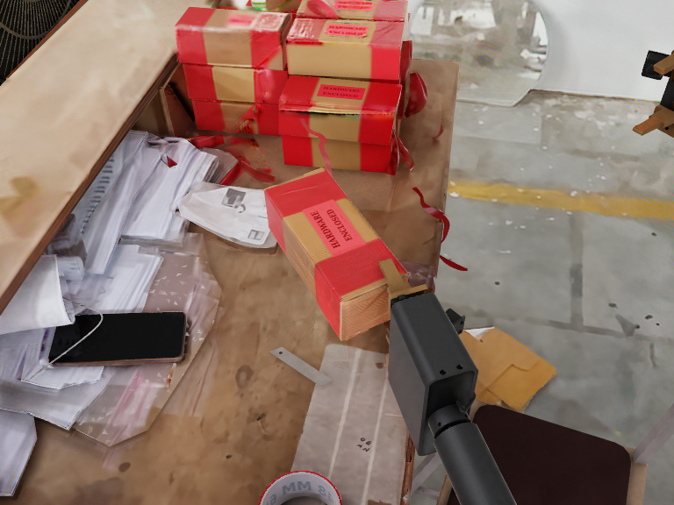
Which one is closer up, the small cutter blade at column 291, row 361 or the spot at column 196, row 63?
The small cutter blade at column 291, row 361.
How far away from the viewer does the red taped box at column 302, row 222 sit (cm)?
Approximately 75.6 centimetres.
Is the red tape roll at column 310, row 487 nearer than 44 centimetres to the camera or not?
No.
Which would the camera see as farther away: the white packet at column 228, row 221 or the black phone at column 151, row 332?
The white packet.
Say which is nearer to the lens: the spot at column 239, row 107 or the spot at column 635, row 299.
The spot at column 239, row 107.
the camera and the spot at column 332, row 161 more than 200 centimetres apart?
No.
